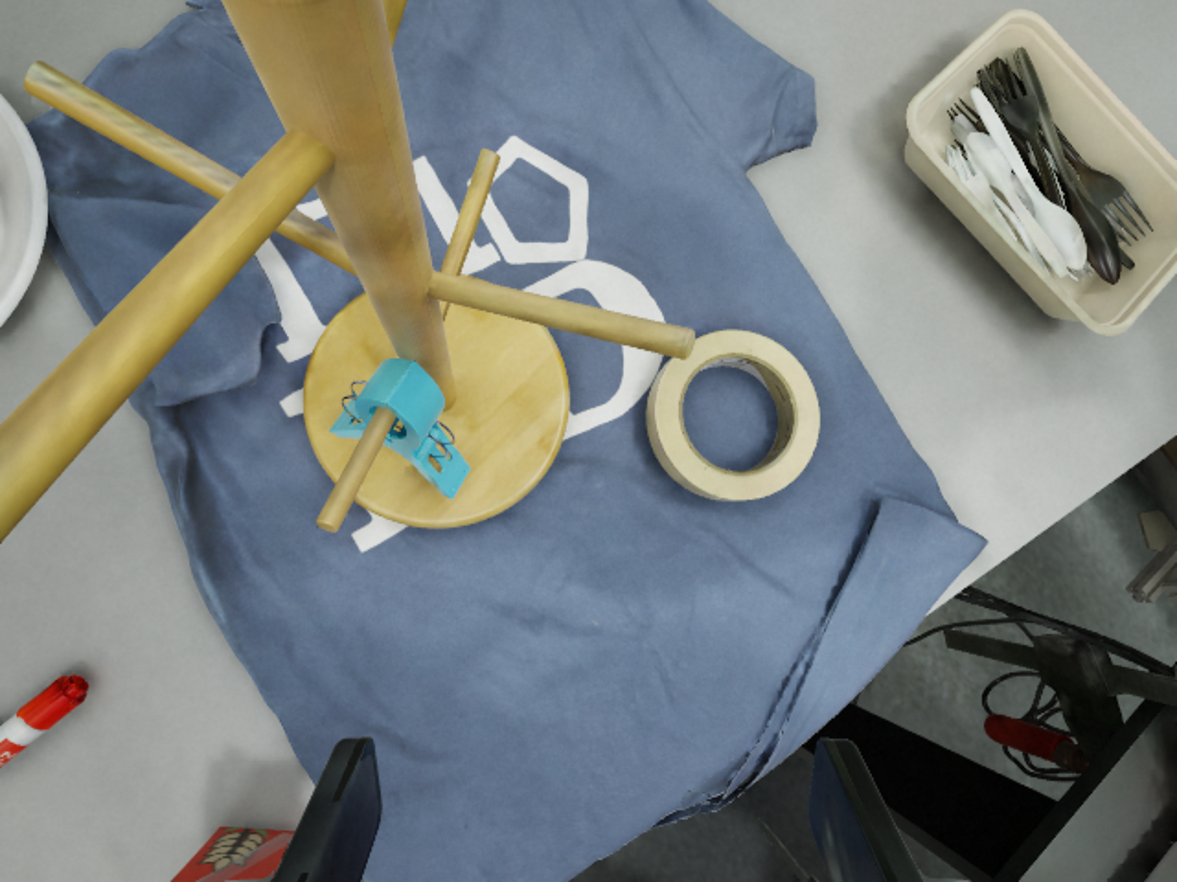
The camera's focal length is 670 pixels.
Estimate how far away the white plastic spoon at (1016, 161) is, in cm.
50.0
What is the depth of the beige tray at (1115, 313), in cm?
48.0
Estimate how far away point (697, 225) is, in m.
0.472
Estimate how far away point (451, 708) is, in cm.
40.6
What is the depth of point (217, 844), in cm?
36.1
